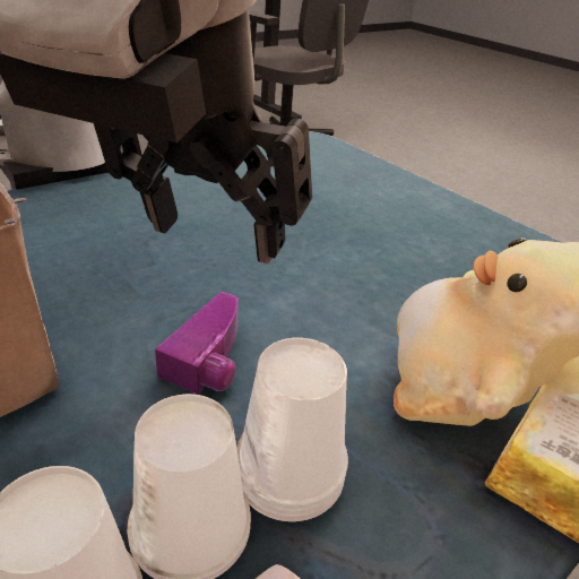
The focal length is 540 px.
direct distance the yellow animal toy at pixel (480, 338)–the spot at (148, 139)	0.259 metres.
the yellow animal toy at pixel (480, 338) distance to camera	0.376 metres.
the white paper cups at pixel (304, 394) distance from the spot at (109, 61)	0.195 metres.
